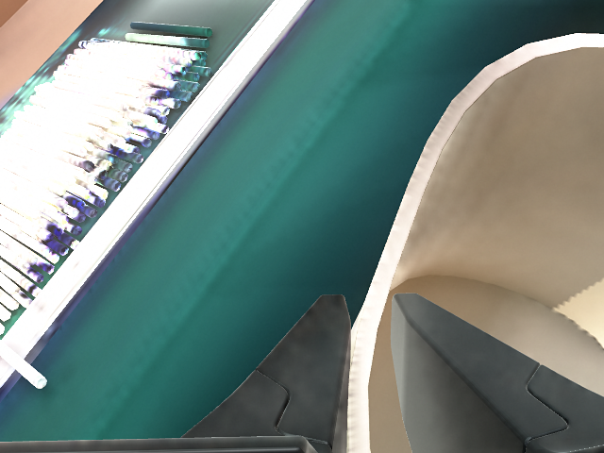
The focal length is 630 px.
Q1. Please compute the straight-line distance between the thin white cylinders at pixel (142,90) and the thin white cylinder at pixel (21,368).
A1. 10.3 inches

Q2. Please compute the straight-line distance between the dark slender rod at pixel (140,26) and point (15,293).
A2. 12.7 inches

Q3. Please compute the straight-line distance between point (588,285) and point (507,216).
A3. 1.9 inches

